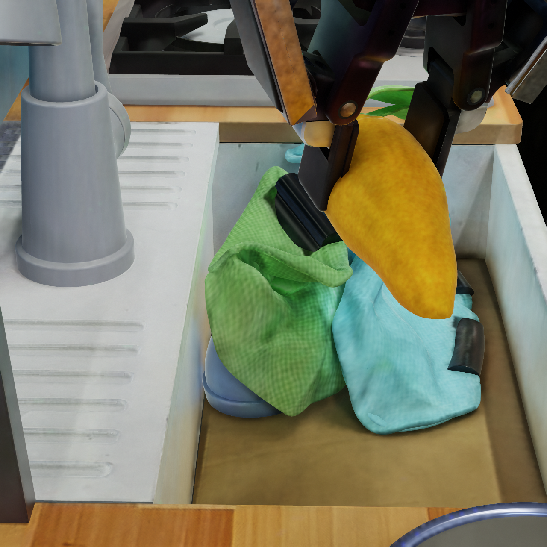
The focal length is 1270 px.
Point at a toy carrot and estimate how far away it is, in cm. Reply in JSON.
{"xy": [407, 227], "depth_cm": 39.2}
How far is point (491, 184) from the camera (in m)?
0.693
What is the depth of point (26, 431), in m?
0.431
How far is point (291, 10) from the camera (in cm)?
36.0
